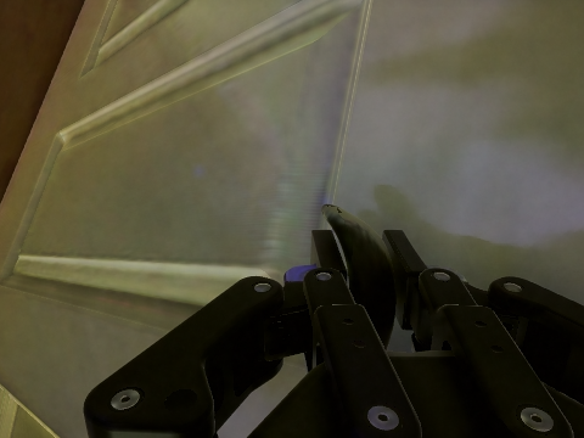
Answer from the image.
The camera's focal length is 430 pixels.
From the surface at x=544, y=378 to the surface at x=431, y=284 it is four centimetres.
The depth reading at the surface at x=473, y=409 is eight centimetres.
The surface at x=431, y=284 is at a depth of twelve centimetres.
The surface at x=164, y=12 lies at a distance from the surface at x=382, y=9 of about forty centimetres.
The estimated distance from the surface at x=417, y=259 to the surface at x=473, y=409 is six centimetres.
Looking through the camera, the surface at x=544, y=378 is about twelve centimetres away.
